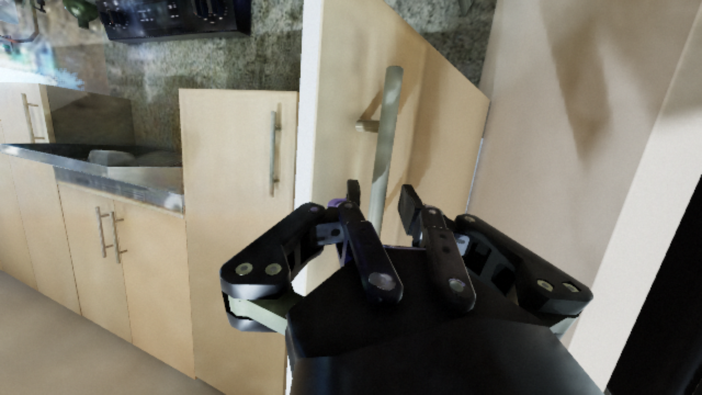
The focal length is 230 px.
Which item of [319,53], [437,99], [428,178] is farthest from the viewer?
[428,178]

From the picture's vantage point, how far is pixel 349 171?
0.610 feet

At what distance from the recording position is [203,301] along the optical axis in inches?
31.65

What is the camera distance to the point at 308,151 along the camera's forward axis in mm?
158

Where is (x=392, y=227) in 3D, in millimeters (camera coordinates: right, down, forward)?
(46, 34, 260)

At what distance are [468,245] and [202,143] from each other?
765 millimetres

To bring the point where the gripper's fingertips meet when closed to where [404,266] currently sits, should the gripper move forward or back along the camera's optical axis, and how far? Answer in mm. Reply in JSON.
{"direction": "back", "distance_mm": 82}

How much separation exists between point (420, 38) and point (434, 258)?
0.711 feet

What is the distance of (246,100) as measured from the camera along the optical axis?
1.956ft

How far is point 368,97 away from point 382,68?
0.092ft

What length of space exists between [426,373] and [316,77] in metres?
0.153

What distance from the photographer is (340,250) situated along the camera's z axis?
0.412 feet

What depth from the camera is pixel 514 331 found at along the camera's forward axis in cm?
4.3

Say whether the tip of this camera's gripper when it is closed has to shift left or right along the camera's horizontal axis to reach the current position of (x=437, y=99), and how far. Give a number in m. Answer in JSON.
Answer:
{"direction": "right", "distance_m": 0.080}

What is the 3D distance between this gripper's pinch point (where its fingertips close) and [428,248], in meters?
0.080

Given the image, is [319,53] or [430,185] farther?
[430,185]

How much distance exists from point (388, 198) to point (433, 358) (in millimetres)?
204

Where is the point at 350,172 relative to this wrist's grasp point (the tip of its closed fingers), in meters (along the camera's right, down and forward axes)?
(-0.020, -0.017, 0.014)

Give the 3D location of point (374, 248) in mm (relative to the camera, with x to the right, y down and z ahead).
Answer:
(9, 19, 88)

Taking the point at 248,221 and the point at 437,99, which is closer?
the point at 437,99

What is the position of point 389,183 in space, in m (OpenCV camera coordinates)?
(0.039, -0.014, 0.236)

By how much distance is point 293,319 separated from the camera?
2.68 inches

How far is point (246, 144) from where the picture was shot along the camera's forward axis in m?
0.621

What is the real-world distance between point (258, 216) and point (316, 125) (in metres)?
0.561

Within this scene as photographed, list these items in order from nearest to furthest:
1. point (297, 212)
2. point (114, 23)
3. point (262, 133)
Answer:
point (297, 212) → point (262, 133) → point (114, 23)

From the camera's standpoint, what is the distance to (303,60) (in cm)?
15.2

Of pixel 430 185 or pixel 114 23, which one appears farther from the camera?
pixel 114 23
